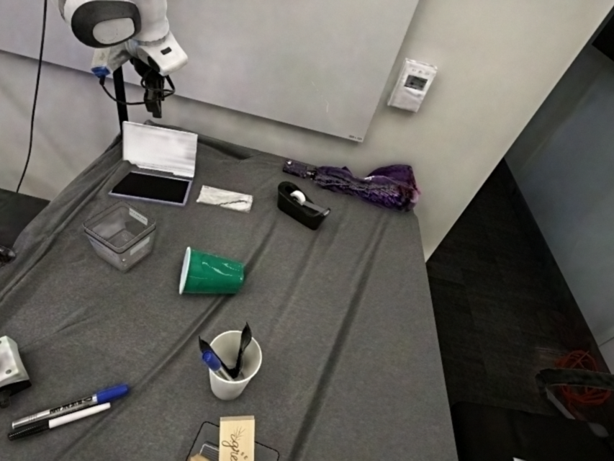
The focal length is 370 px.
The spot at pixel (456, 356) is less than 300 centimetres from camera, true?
yes
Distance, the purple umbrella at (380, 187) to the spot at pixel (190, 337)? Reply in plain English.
Looks like 67.2 centimetres.
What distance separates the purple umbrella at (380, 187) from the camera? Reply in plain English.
That's 109.9 centimetres.
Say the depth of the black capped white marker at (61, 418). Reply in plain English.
Its depth is about 56.0 centimetres.
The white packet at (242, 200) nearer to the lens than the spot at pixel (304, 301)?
no
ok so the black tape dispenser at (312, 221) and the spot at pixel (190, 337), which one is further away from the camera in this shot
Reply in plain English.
That would be the black tape dispenser at (312, 221).
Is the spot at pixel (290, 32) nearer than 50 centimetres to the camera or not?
no
